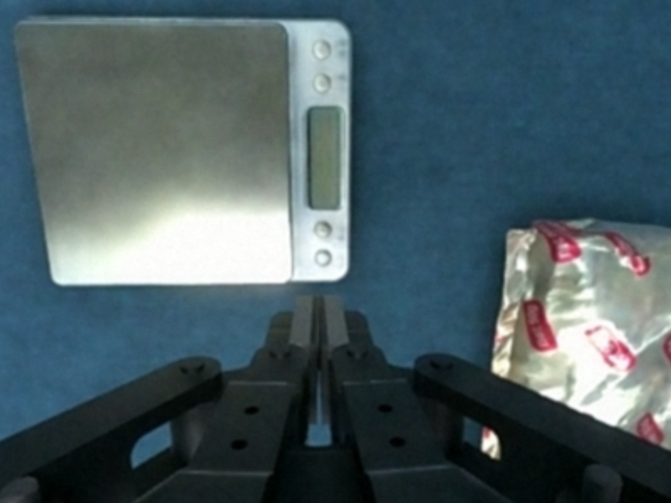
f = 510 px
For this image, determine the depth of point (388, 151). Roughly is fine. 0.21 metres.
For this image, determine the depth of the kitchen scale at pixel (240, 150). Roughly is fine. 0.19 metres.
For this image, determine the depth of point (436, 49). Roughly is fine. 0.20 metres.
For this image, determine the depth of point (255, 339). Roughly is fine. 0.23 metres.
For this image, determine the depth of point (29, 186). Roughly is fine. 0.21 metres.
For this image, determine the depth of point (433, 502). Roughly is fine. 0.06 metres.
